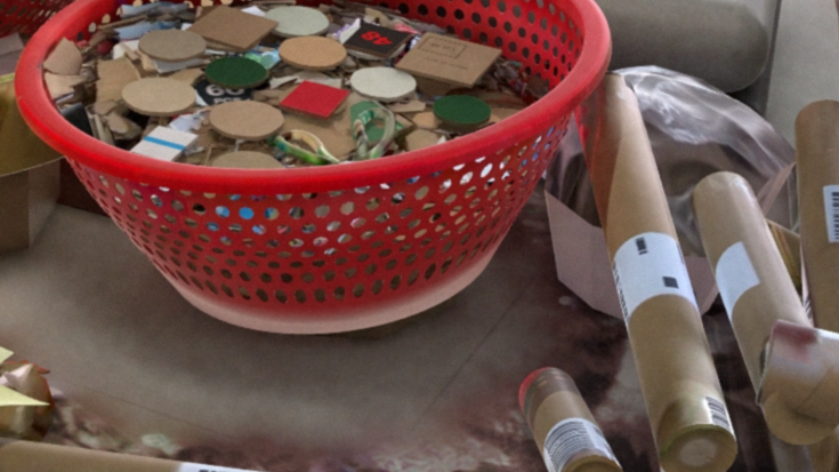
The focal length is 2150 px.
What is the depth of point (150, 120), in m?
1.711
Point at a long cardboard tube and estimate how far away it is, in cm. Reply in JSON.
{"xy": [823, 244], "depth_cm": 165.1}
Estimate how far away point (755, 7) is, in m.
1.948
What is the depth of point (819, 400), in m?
1.410
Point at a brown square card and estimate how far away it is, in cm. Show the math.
Location: (424, 61)
Opposite edges: (409, 50), (488, 69)
Size in the image = √((488 − 409)² + (69 − 50)²) = 81 px
Real size ≈ 7.2 cm
Depth = focal length × real size / size in the image = 2150 × 7.2 / 81 = 191.1 cm
